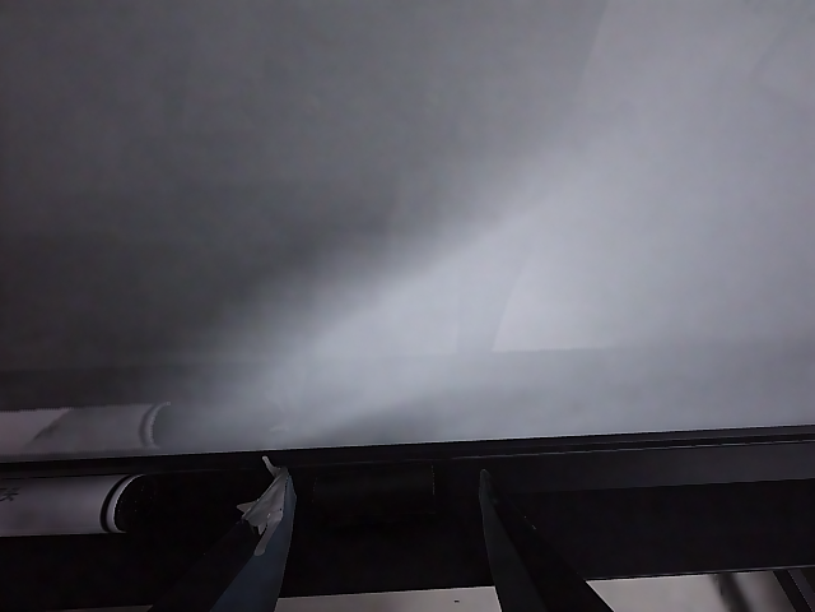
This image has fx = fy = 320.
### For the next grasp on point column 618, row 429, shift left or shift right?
Right for point column 618, row 429.

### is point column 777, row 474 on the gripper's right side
Yes.

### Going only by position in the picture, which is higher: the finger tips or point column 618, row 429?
In the picture, point column 618, row 429 appears higher than the finger tips.

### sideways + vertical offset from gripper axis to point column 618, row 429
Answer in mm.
Aligning the claw with point column 618, row 429 in the tool frame takes 73 millimeters right and 15 millimeters up.

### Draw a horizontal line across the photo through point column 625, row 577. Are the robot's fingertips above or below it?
In the photo, the robot's fingertips are above point column 625, row 577.

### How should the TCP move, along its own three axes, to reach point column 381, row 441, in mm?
It's 1 millimeter left, 12 millimeters up and 9 millimeters forward.

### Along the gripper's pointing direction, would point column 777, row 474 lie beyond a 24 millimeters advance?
No.

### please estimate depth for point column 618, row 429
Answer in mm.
100 millimeters, roughly.

